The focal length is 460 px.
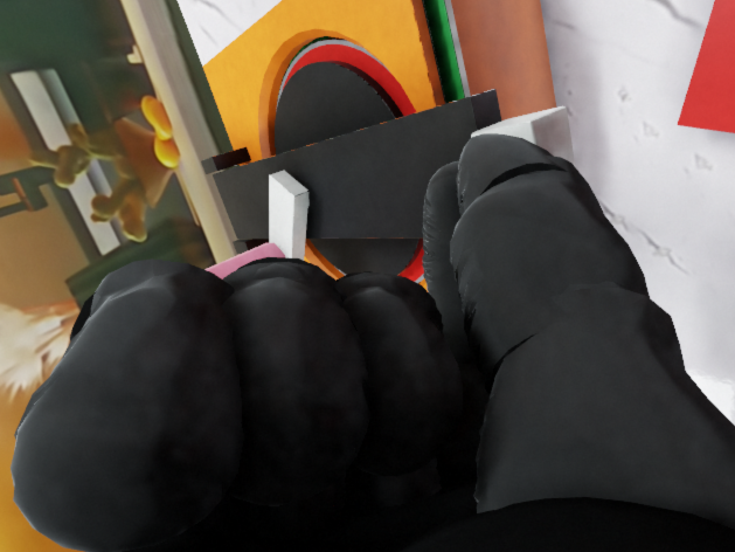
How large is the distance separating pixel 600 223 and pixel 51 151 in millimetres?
654

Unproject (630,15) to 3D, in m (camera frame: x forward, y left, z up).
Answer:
(0.174, -0.098, 0.097)

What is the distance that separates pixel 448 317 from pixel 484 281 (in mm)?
51

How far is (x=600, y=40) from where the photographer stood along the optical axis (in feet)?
0.605

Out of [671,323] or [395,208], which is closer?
[671,323]

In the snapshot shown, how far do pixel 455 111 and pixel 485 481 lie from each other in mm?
105

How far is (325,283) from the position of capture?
0.066m

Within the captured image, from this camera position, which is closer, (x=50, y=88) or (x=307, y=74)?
(x=307, y=74)

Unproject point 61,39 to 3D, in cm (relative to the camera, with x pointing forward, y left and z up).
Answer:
(54.7, 35.9, 27.7)

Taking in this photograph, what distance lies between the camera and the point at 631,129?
189mm

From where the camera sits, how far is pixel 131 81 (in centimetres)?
60.0

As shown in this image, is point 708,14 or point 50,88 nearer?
point 708,14

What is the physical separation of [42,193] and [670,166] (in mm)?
631

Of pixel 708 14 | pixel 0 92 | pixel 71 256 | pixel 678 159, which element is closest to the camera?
pixel 708 14

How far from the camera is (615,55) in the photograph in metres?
0.183

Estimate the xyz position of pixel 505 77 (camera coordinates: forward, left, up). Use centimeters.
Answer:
(18.2, -5.4, 7.7)

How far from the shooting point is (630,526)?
1.30 inches

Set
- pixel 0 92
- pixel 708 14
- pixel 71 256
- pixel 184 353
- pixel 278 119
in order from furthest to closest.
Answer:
1. pixel 71 256
2. pixel 0 92
3. pixel 278 119
4. pixel 708 14
5. pixel 184 353

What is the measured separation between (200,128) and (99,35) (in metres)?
0.153

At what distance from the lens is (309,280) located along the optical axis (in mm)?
65

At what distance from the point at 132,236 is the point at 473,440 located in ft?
2.076

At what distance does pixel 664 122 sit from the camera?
0.180 m

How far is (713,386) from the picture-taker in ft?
0.677
